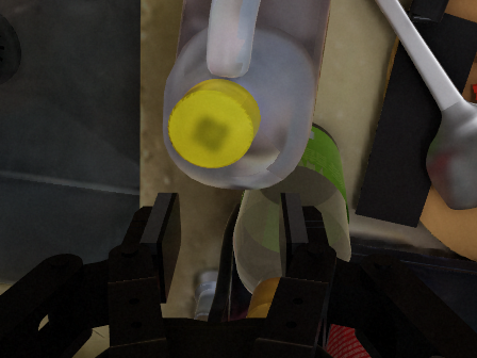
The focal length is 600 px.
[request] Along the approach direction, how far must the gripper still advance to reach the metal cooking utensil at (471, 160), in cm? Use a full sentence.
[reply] In the pointing direction, the distance still to close between the jaws and the metal cooking utensil at (471, 160) is 24.0 cm.
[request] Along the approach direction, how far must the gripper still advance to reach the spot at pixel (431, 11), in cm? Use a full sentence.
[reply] In the pointing direction, the distance still to close between the jaws and the spot at pixel (431, 11) is 25.1 cm.
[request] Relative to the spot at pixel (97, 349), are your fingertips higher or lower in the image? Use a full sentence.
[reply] The fingertips are higher in the image.
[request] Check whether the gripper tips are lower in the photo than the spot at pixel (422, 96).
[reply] Yes.
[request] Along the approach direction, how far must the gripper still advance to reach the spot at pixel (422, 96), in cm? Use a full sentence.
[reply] In the pointing direction, the distance still to close between the jaws and the spot at pixel (422, 96) is 26.5 cm.
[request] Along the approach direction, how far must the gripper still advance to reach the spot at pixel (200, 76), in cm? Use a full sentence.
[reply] In the pointing direction, the distance still to close between the jaws and the spot at pixel (200, 76) is 7.9 cm.
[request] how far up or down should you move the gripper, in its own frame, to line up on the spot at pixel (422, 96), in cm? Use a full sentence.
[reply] In the gripper's own frame, the vertical correction needed to align with the spot at pixel (422, 96) is 3.6 cm down.
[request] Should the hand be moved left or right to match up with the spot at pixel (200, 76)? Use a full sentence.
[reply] The spot at pixel (200, 76) lies to the gripper's left.
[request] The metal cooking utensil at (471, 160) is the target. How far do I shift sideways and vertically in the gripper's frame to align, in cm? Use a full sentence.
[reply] The alignment correction needed for the metal cooking utensil at (471, 160) in the tool frame is 17.6 cm right and 7.9 cm down.
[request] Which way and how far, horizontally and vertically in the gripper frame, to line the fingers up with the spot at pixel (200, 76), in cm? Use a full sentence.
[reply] Aligning the claw with the spot at pixel (200, 76) in the gripper frame takes 1.5 cm left and 3.1 cm up.
